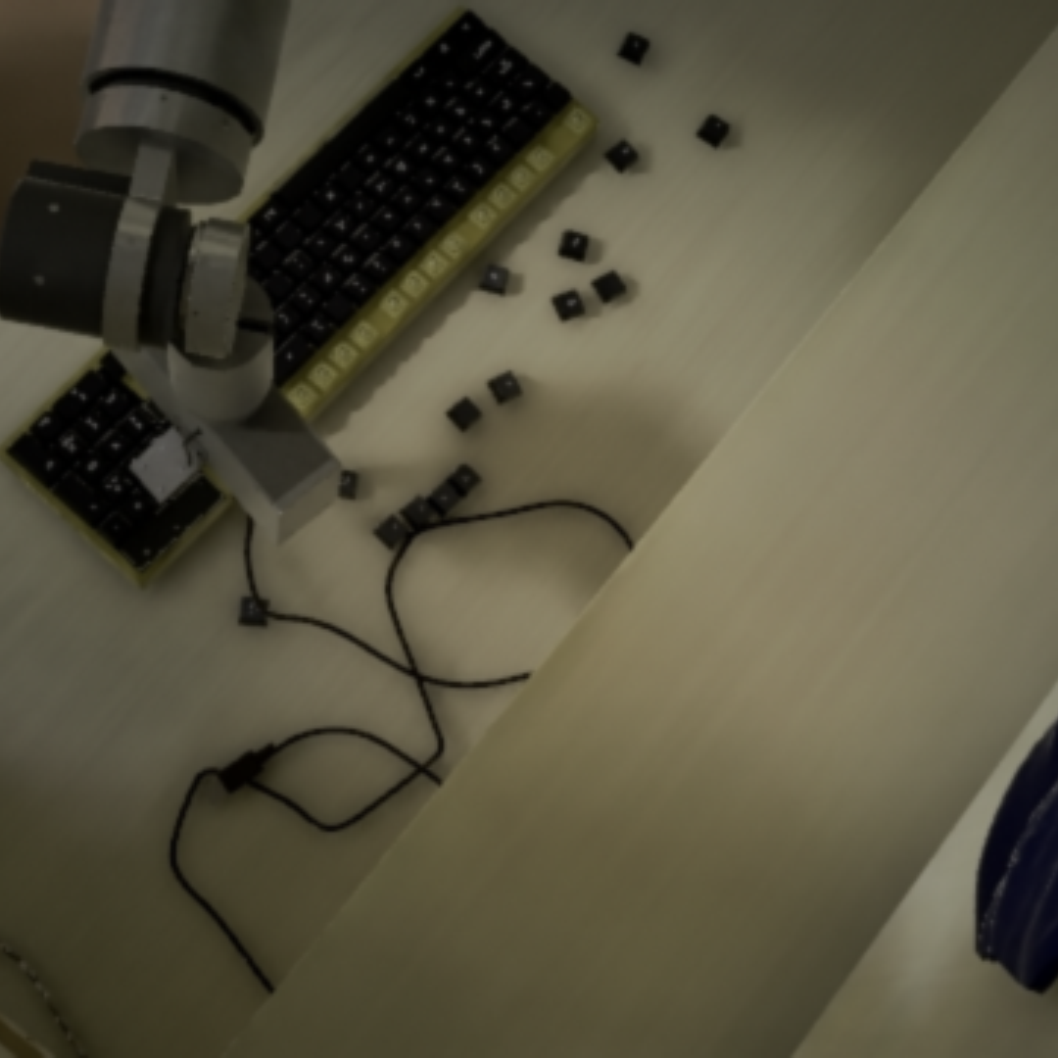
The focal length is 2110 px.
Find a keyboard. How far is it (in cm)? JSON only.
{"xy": [427, 195], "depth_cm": 135.3}
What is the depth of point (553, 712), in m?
1.050
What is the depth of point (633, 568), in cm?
107.5
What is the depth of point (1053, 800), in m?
0.783
